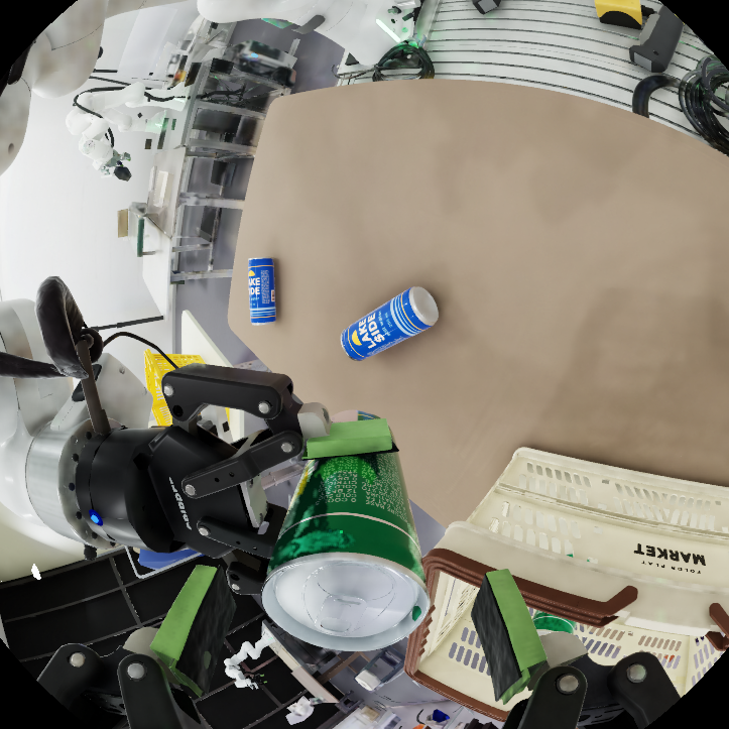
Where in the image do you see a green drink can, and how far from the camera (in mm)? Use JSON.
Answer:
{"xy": [349, 558], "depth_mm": 72}

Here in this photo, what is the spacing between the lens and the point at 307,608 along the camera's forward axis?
3.20 inches

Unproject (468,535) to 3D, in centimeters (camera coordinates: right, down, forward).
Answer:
(7.8, 12.9, 20.7)

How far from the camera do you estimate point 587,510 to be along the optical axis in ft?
0.69

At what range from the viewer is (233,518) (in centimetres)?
13.9

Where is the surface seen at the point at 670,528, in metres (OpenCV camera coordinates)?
(0.258, 0.141, 0.153)

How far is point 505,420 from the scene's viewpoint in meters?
0.35

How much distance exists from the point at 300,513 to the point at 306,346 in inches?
19.71

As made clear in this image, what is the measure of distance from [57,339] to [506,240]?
0.38m

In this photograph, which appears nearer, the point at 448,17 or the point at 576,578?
the point at 576,578

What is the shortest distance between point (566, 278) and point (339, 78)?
0.70m

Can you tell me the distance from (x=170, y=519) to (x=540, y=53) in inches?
28.49

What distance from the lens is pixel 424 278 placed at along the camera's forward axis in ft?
1.28

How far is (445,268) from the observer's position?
0.37 metres

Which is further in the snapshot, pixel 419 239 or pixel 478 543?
pixel 419 239

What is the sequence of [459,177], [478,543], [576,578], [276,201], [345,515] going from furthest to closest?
1. [276,201]
2. [459,177]
3. [478,543]
4. [576,578]
5. [345,515]

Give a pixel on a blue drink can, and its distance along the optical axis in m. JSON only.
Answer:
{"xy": [414, 319], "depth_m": 0.355}

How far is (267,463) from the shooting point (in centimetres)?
13.1

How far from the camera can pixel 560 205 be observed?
0.26m
